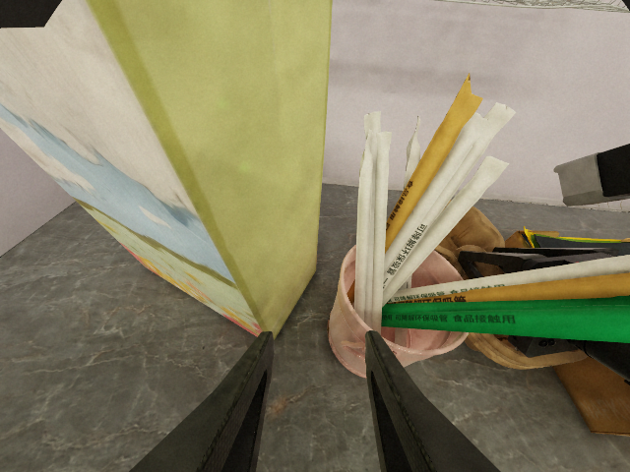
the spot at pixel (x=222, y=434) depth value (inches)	1.9
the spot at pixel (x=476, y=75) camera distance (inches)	12.3
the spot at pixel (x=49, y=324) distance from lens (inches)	9.1
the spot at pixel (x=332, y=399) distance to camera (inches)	7.8
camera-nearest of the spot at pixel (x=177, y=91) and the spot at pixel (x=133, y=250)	spot at pixel (x=177, y=91)
